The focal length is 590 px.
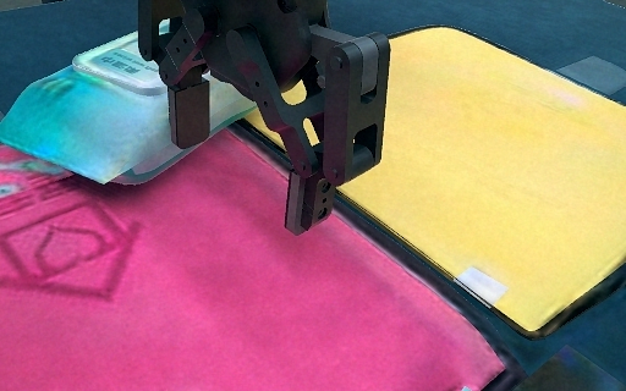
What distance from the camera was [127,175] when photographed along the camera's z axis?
1.073ft

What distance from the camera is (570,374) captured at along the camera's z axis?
0.281 meters

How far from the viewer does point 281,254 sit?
31.9 centimetres

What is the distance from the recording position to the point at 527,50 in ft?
1.911

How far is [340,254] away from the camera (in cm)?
32.4

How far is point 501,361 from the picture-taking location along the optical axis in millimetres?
279

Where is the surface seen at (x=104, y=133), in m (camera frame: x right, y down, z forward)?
(-0.116, -0.034, 0.329)

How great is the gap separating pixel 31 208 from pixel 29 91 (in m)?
0.072

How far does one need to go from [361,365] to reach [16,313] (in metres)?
0.160

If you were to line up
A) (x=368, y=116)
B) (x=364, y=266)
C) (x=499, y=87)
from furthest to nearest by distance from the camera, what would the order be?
(x=499, y=87) → (x=364, y=266) → (x=368, y=116)

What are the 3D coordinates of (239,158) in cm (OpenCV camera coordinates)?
(-4.8, -2.4, 38.4)

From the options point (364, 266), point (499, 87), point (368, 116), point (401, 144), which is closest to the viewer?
point (368, 116)

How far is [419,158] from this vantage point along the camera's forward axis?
407 millimetres

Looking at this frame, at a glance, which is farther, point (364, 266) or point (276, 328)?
point (364, 266)

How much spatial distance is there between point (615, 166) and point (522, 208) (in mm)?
103

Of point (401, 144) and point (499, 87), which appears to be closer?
point (401, 144)

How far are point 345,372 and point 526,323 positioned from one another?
0.101 m

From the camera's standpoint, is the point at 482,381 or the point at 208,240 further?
the point at 208,240

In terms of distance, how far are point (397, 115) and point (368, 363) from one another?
230 mm

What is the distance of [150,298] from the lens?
286mm

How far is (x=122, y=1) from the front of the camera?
0.570m

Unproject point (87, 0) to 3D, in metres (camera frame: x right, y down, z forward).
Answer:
(-0.215, -0.186, 0.563)

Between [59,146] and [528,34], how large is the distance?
1.588 ft
